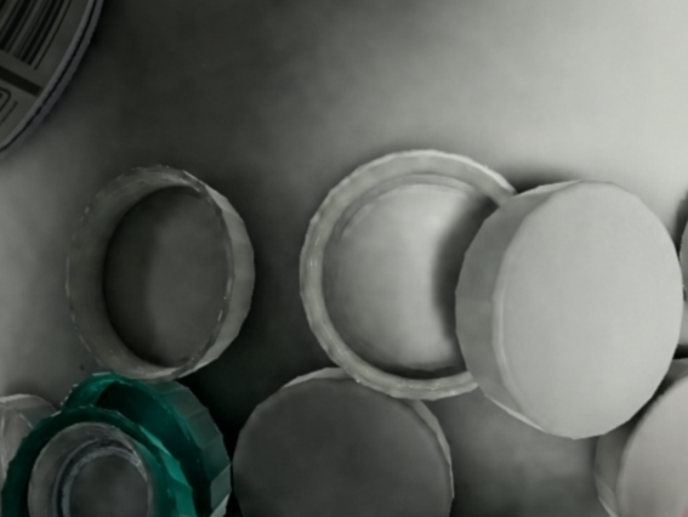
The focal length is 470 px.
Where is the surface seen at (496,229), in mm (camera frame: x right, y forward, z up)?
(21, 62, 4)

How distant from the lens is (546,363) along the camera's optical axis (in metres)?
0.057

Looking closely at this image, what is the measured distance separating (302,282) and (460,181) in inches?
1.31

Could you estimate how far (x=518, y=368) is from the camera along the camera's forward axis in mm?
56

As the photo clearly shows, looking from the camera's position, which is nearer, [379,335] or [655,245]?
[655,245]

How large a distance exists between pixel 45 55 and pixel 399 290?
0.336 ft

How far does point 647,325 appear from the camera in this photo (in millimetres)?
61

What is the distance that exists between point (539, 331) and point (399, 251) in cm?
3.3

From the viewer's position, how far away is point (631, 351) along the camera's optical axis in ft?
0.199

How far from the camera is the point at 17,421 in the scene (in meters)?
0.101

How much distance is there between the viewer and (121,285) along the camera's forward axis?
0.096 metres

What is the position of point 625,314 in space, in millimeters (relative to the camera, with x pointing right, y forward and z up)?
(41, 60, -8)

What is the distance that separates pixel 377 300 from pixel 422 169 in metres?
0.024

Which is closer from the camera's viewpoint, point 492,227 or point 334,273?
point 492,227

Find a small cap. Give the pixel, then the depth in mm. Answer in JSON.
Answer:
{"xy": [86, 499], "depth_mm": 74}

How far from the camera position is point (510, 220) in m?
0.060

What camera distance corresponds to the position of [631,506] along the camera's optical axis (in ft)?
0.202

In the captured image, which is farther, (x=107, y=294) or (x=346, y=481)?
(x=107, y=294)

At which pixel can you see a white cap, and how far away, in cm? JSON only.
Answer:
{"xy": [545, 318], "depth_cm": 5.7}
